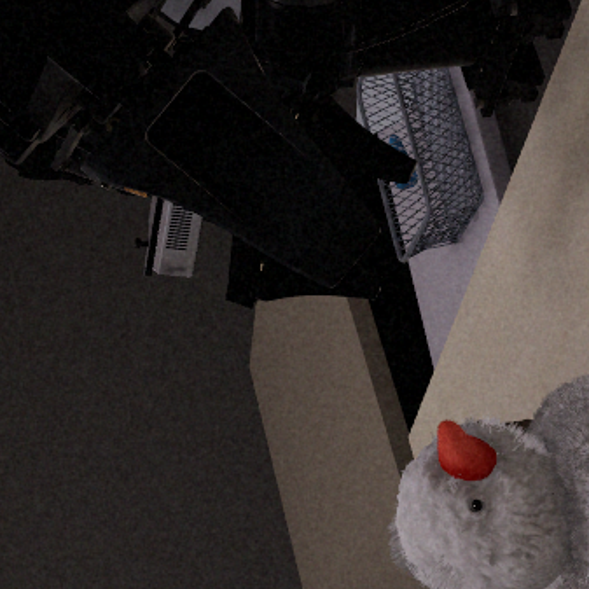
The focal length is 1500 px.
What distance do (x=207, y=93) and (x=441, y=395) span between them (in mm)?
1048

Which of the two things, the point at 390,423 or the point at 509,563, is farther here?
the point at 390,423

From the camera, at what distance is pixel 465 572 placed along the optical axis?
2.651 ft

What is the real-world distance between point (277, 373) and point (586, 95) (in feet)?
4.300

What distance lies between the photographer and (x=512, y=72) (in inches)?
41.55

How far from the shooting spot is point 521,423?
0.900 metres

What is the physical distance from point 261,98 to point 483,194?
0.973m

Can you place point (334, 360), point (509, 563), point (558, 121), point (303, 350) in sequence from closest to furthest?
1. point (509, 563)
2. point (558, 121)
3. point (334, 360)
4. point (303, 350)

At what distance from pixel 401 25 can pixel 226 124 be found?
0.637 metres

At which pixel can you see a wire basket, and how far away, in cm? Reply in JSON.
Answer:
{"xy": [418, 243], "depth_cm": 138.1}

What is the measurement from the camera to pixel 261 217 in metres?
0.390

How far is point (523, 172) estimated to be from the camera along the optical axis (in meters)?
1.119

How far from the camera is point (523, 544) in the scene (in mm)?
797

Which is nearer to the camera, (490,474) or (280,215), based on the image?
(280,215)

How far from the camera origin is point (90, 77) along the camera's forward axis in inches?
13.91

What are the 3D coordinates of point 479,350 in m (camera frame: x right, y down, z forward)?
(0.156, 0.047, 1.280)

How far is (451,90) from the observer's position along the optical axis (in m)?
1.366

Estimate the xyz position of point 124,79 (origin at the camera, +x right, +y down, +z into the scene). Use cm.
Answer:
(-4.0, -5.1, 35.4)
